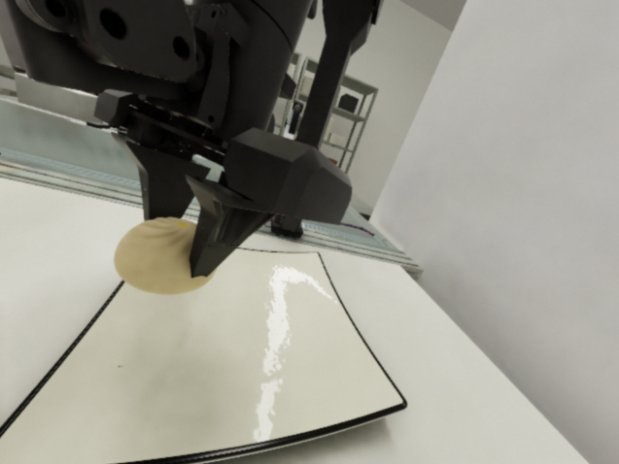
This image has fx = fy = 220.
**How far from the camera would you say the point at (x=494, y=378) is (millimetres)? Tell me briefly.**
Approximately 244 millimeters.

**Of the two, the beige round food at (x=159, y=260) and the point at (x=436, y=79), which is closest to the camera? Tell me briefly.**
Looks like the beige round food at (x=159, y=260).

**Is the point at (x=50, y=173) further away from the camera than the point at (x=130, y=294)?**
Yes

